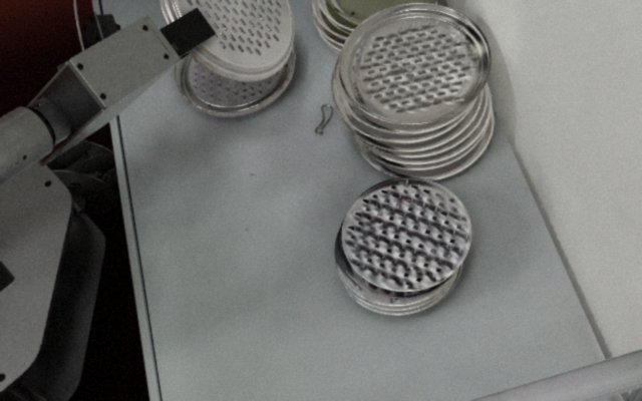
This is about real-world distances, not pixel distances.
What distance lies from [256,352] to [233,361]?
0.024 meters

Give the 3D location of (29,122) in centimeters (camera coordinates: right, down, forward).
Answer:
(-21.9, -5.8, 62.9)

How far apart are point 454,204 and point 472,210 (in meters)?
0.076

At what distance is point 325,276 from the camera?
84.0cm

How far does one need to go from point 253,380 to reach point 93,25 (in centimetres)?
35.4

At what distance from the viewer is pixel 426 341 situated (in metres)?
0.791

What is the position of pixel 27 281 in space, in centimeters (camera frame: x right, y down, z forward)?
(-47.3, 13.0, 135.1)

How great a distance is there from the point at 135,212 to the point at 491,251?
0.380 meters

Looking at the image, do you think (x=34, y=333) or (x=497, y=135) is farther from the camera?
(x=34, y=333)

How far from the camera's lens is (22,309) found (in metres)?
1.327

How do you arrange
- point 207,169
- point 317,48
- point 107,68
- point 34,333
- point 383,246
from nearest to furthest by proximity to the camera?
point 107,68 → point 383,246 → point 207,169 → point 317,48 → point 34,333

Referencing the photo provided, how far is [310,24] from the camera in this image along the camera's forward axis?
1.010 metres

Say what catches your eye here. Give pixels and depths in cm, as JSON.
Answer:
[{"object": "slotted lid", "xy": [350, 73], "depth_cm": 85.5}, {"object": "toothed disc", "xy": [433, 240], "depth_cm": 76.8}, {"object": "round slotted metal plate", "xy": [239, 64], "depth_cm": 78.3}]

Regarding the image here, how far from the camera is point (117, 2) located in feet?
3.532

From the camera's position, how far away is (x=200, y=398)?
2.607ft

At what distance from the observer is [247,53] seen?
792 mm

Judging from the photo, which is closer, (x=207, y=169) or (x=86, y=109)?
(x=86, y=109)

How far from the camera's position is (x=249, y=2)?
0.813 metres
